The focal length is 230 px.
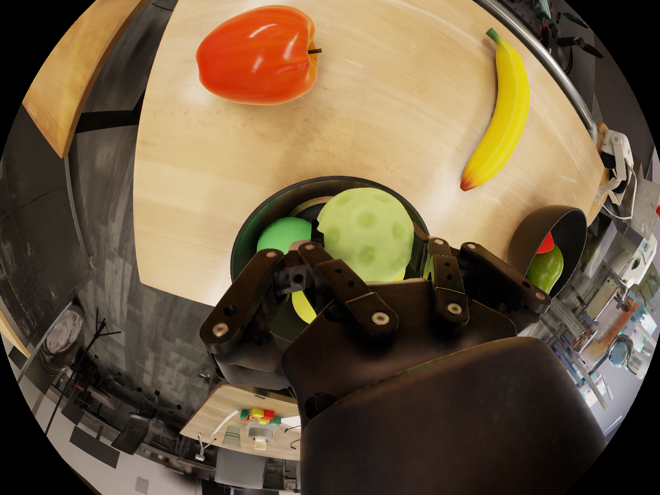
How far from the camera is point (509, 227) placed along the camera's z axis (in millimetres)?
254

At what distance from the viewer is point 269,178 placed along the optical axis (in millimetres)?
203

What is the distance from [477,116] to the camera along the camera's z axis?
0.185m

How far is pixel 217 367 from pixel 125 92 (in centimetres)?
146.8

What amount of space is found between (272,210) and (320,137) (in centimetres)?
7.7

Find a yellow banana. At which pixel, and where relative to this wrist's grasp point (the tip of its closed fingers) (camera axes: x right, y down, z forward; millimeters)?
[512, 68], offset (161, -165, -30)

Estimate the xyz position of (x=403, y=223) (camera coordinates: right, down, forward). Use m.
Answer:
(0.041, -0.013, 0.125)

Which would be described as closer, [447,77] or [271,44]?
[271,44]

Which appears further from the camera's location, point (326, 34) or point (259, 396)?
point (259, 396)

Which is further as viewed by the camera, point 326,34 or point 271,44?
point 326,34

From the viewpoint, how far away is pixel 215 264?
240mm

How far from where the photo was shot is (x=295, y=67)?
0.106 meters

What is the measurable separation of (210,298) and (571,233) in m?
0.540

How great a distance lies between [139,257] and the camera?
8.82 inches

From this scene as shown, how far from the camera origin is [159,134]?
0.166 meters

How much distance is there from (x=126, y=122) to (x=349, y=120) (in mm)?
751

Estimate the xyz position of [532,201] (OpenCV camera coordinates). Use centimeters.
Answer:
(28.4, -6.4, 23.8)

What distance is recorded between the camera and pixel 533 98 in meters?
0.169

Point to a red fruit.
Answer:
(261, 47)
